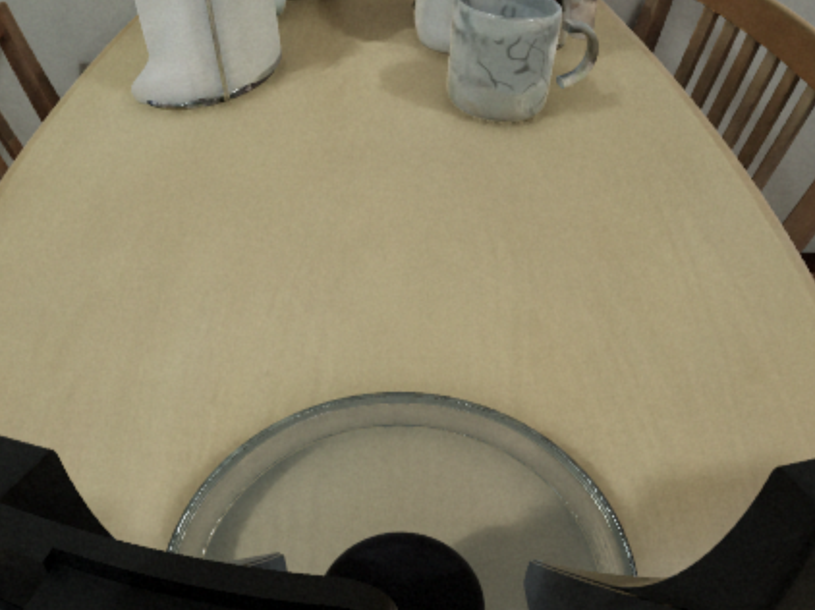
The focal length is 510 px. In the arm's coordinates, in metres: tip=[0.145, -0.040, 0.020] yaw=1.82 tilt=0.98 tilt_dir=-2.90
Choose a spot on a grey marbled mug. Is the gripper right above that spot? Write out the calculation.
Grey marbled mug: at (495, 70)
Where the gripper would land: (406, 574)
Error right in the image ~ 0.067 m
Error up in the image ~ 0.365 m
Image right, in the arm's axes = (cos(yaw), sin(yaw)) = (cos(1.82), sin(1.82)) = (-0.247, 0.969)
Image up, in the arm's axes = (-sin(yaw), cos(yaw)) = (-0.969, -0.247)
Move = error right * image right + error up * image up = 0.067 * (-0.247, 0.969) + 0.365 * (-0.969, -0.247) = (-0.370, -0.025) m
Goal = tip + move = (0.145, -0.040) + (-0.370, -0.025) = (-0.225, -0.065) m
Distance to move = sqrt((-0.370)**2 + (-0.025)**2) = 0.371 m
Lined up (within 0.02 m)? 0.371 >= 0.02, so no
